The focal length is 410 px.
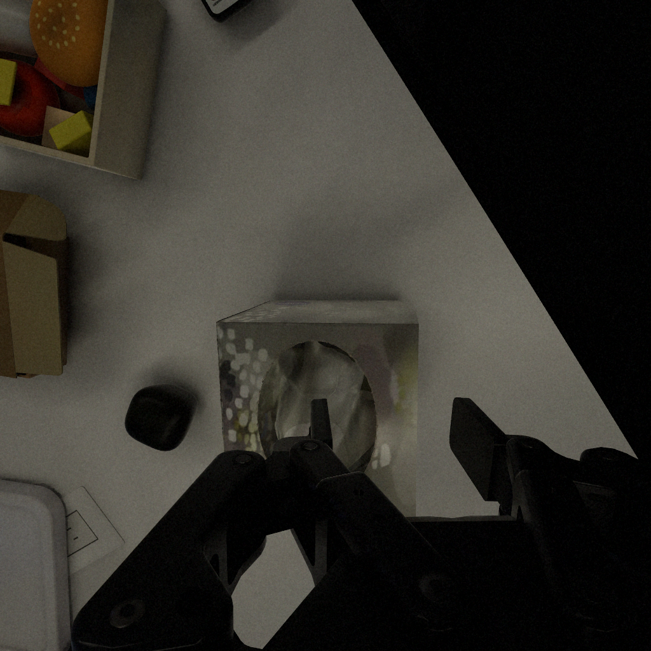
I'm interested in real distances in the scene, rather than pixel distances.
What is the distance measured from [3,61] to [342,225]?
0.263 meters

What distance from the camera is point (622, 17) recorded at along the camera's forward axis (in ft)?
3.000

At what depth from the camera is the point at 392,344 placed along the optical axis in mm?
218

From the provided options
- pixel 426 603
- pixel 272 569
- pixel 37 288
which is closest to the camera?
pixel 426 603

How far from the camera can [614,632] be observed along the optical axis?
61mm

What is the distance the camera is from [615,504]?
4.37 inches

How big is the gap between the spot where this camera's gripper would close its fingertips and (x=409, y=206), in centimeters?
21.4

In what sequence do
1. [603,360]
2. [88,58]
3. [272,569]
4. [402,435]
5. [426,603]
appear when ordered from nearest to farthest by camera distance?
[426,603]
[402,435]
[88,58]
[272,569]
[603,360]

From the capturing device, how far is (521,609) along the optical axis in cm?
7.0

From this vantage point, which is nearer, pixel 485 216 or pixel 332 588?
pixel 332 588

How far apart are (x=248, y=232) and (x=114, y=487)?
0.943 feet

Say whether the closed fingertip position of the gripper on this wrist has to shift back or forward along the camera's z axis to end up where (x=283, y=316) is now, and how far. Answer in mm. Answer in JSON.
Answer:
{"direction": "forward", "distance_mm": 82}

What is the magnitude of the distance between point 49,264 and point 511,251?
0.990m

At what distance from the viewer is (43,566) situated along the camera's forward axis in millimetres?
418

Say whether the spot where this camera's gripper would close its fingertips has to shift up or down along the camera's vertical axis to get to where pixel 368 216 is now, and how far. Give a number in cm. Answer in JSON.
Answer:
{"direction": "up", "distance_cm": 12.6}

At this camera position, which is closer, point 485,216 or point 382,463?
point 382,463

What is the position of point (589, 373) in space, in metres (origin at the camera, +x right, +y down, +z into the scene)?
(0.677, 0.123, 1.060)

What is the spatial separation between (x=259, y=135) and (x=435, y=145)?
0.460 ft

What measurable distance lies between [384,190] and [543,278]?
2.818 ft

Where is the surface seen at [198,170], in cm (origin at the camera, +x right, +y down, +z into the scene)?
(-10.6, -13.0, 34.5)

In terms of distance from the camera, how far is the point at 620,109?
946 mm

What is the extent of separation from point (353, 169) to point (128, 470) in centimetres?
35.2

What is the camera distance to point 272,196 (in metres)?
0.342

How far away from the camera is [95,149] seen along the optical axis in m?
0.289

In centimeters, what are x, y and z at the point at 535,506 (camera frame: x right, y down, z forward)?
(4.4, 3.8, 8.7)

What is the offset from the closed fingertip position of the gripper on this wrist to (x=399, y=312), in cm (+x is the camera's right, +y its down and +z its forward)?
(2.3, -4.6, 10.2)

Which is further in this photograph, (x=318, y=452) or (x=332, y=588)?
(x=318, y=452)
